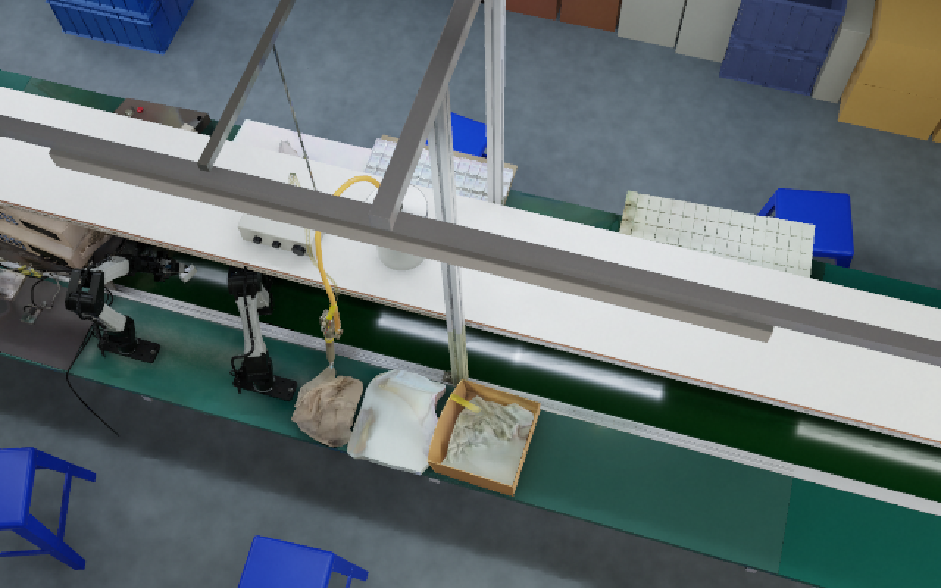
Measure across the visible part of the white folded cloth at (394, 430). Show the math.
True size ≈ 31.0 cm
Edges: (385, 465), (411, 372)
Apparent size = sqrt((411 - 385)^2 + (465 - 372)^2) = 97 px
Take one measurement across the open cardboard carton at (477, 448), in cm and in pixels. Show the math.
True size ≈ 29.6 cm
Edges: (467, 481), (496, 389)
Apparent size = sqrt((496 - 467)^2 + (481 - 389)^2) = 96 px
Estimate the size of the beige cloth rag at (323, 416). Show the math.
True size ≈ 21.7 cm
Edges: (316, 440), (337, 376)
Apparent size = sqrt((337 - 316)^2 + (440 - 376)^2) = 67 px
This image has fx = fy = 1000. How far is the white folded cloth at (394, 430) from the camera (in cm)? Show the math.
Distance = focal length * true size / apparent size = 1000 * 31.0 / 97 = 319.6 cm
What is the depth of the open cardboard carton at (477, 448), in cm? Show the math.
Distance = focal length * true size / apparent size = 1000 * 29.6 / 96 = 308.3 cm
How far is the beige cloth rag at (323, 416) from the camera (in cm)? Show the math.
Distance = focal length * true size / apparent size = 1000 * 21.7 / 67 = 323.9 cm
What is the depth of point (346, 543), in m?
3.719
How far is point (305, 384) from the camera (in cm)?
319.1
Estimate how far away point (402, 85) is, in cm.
472.5
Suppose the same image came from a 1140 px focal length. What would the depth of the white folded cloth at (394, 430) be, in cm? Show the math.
Distance = focal length * true size / apparent size = 1140 * 31.0 / 97 = 364.3 cm
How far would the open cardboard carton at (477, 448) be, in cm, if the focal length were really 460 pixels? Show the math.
Distance = focal length * true size / apparent size = 460 * 29.6 / 96 = 141.8 cm
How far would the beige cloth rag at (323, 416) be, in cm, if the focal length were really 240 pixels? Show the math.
Distance = focal length * true size / apparent size = 240 * 21.7 / 67 = 77.7 cm
